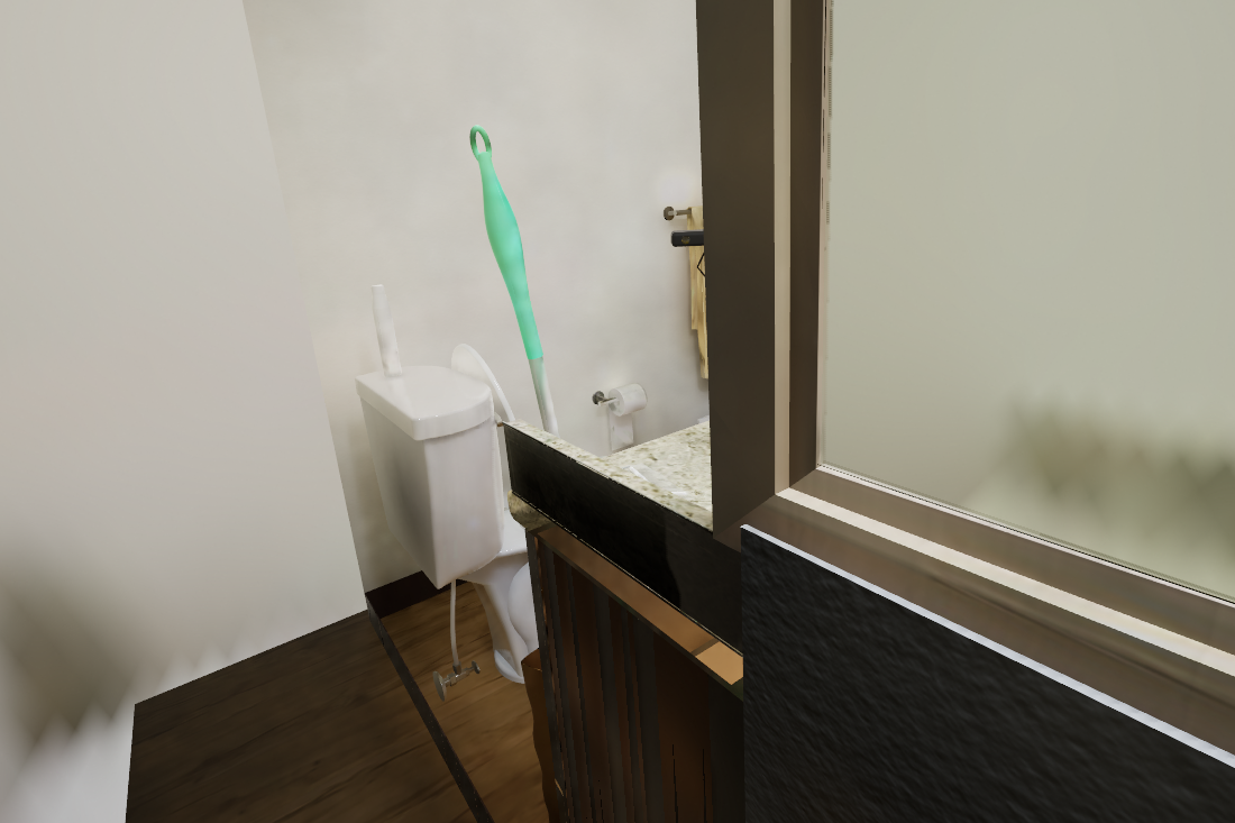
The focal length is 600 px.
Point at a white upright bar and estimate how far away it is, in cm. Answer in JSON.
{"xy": [382, 301], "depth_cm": 134.6}
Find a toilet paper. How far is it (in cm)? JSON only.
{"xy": [639, 400], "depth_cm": 208.7}
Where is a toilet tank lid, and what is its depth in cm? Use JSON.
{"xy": [470, 401], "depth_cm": 114.3}
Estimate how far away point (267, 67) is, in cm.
140.9
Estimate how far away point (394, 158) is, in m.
1.60
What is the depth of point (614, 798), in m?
0.61
